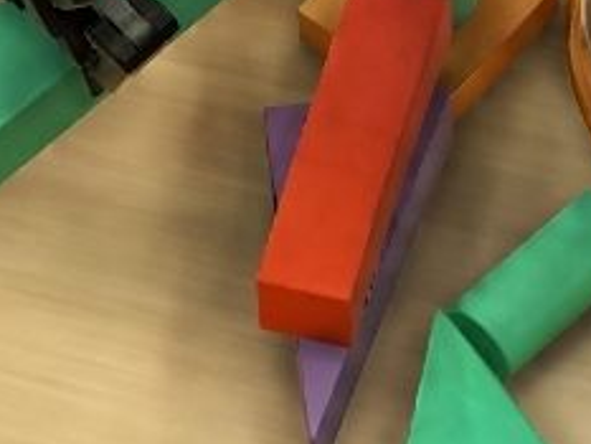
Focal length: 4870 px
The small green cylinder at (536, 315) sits 1.86 m from the camera.
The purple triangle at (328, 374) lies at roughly 1.84 m from the camera.
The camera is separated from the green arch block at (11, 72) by 1.84 m.
